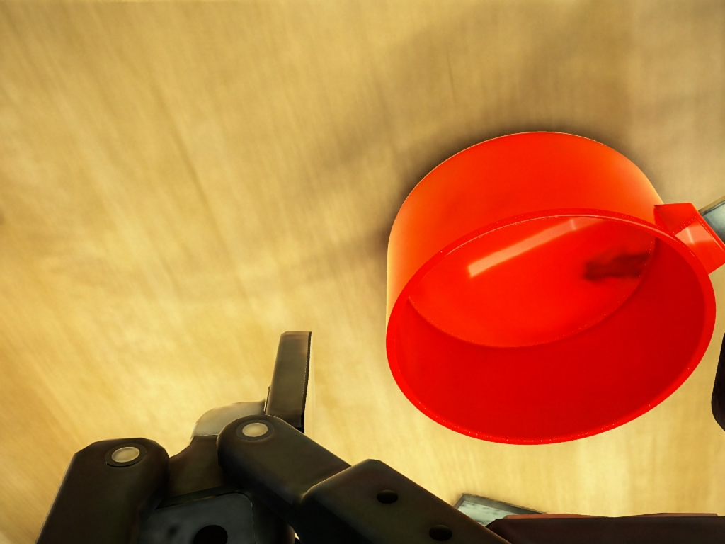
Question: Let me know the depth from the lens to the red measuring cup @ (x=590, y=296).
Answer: 20.1 cm

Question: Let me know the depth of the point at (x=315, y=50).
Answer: 16.1 cm

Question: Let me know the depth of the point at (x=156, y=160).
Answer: 17.9 cm

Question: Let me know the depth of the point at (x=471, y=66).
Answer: 16.3 cm

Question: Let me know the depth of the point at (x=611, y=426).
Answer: 18.4 cm

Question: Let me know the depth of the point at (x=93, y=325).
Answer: 21.4 cm

